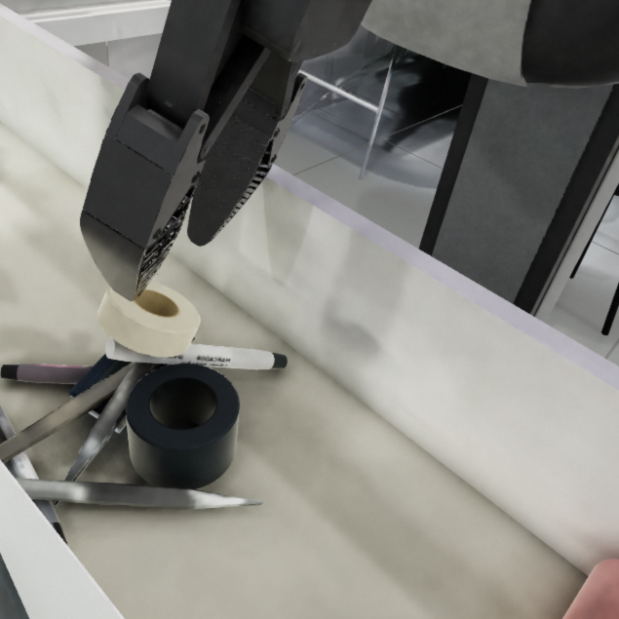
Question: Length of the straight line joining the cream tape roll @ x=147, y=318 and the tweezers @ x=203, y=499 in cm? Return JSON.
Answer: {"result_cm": 8.9}

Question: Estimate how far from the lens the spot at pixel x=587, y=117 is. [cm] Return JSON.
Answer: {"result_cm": 49.4}

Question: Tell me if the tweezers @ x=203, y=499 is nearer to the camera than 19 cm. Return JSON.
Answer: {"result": false}

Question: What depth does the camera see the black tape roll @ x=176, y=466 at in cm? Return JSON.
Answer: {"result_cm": 27.6}

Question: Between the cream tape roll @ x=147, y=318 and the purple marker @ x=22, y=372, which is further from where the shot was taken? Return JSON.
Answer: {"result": "purple marker"}

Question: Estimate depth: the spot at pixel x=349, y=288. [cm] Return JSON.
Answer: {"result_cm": 32.1}

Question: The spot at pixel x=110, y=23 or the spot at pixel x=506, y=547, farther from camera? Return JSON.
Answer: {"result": "spot at pixel x=110, y=23"}

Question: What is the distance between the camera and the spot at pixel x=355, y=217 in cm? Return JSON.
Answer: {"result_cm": 31.2}

